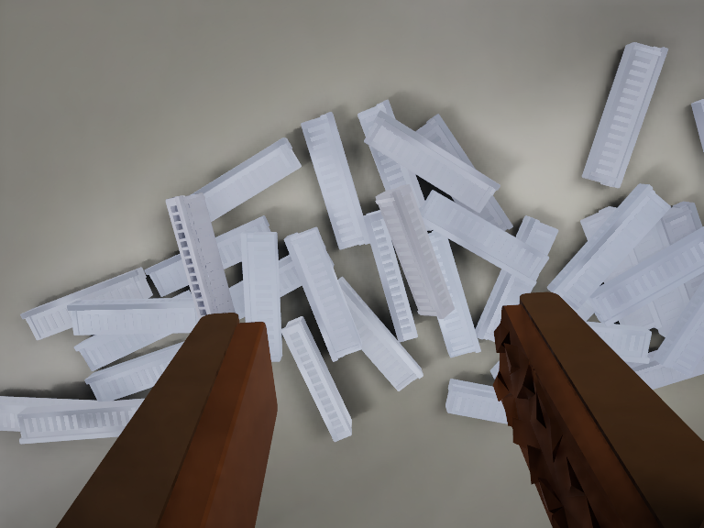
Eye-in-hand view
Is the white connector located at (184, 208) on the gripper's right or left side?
Left
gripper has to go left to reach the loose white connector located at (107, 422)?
Yep
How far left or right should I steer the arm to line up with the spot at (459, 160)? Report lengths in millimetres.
Right 20 millimetres
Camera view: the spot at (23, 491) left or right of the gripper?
Left
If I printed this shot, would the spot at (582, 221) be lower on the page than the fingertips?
Nope
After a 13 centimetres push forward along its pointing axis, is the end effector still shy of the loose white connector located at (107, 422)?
Nope
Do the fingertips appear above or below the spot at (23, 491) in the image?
Above
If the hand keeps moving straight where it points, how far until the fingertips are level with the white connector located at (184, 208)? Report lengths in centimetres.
6.3 centimetres
